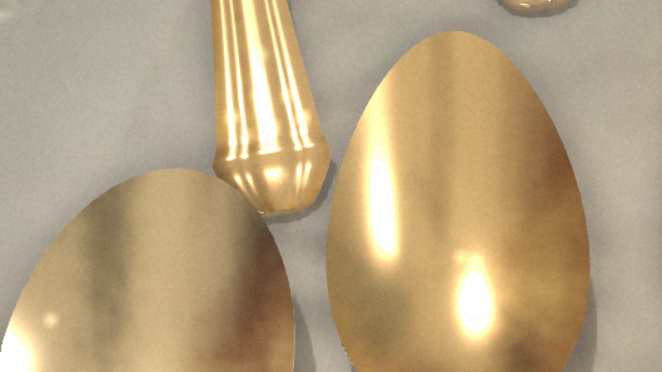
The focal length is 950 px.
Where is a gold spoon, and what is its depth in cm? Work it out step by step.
Pixel: (463, 162)
Opposite edges: (329, 301), (588, 301)
Size in pixels = 588 - 329 = 259 px
Physical size ≈ 3.3 cm
Depth = focal length * physical size / size in pixels = 950 * 3.3 / 259 = 12.1 cm
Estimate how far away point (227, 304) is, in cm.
12.7
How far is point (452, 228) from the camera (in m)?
0.133
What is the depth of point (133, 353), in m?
0.127
